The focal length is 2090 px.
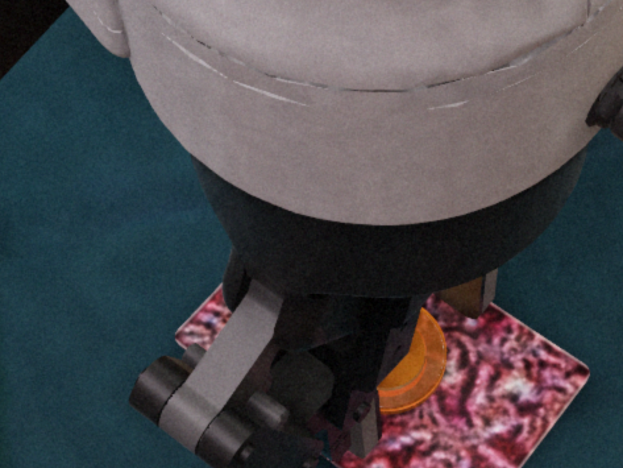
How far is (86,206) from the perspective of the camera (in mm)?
536

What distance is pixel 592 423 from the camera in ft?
1.658

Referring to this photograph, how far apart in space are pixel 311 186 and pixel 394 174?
1.4cm

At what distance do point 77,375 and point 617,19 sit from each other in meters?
0.248

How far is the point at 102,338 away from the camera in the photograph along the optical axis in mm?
520

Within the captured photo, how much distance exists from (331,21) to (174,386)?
0.448 ft

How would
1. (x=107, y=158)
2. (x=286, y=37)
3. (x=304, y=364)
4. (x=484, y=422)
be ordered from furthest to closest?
(x=107, y=158) > (x=484, y=422) > (x=304, y=364) > (x=286, y=37)

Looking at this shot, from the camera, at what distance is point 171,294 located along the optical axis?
1.721 ft

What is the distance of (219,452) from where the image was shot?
1.290 feet

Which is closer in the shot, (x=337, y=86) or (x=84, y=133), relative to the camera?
(x=337, y=86)

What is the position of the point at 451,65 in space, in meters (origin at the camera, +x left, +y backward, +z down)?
(-0.019, -0.283, -0.023)

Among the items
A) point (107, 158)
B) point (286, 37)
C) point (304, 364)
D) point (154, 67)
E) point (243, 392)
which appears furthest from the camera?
point (107, 158)

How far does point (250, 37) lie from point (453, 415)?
237 mm

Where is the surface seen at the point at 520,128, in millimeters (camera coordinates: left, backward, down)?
(-31, -308, -15)

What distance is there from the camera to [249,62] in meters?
0.288

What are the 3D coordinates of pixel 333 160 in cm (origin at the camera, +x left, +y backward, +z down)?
(-0.3, -30.9, -1.1)

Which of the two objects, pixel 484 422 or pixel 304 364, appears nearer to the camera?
pixel 304 364

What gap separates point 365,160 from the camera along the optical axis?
1.009ft

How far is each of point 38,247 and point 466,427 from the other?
0.388ft

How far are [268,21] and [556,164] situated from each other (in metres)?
0.068

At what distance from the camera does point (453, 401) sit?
0.507 meters

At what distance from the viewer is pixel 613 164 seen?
0.534 m

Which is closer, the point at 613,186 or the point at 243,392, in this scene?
the point at 243,392
